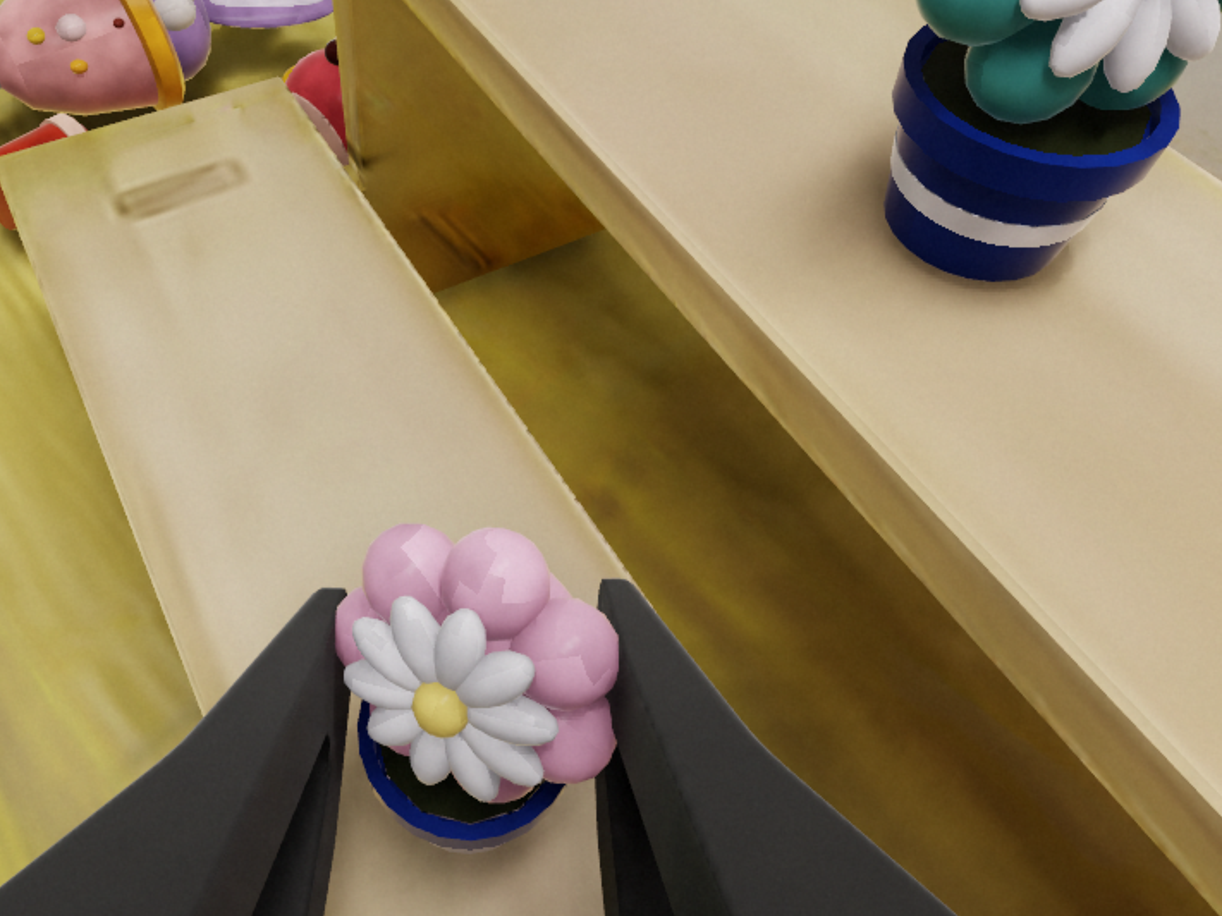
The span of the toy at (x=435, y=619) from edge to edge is one inch.
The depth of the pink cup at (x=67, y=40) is ten inches.
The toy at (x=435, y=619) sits four inches from the camera.
